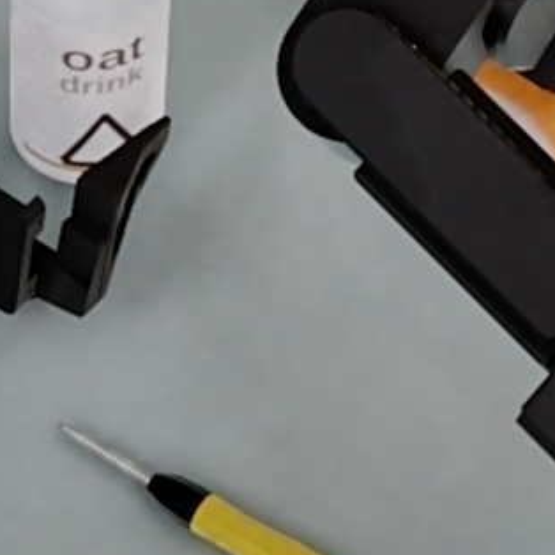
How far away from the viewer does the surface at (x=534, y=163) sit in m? 1.59 m
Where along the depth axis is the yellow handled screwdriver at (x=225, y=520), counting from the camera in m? 1.76 m
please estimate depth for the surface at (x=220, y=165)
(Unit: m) 1.88 m
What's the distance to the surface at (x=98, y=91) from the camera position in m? 1.80 m
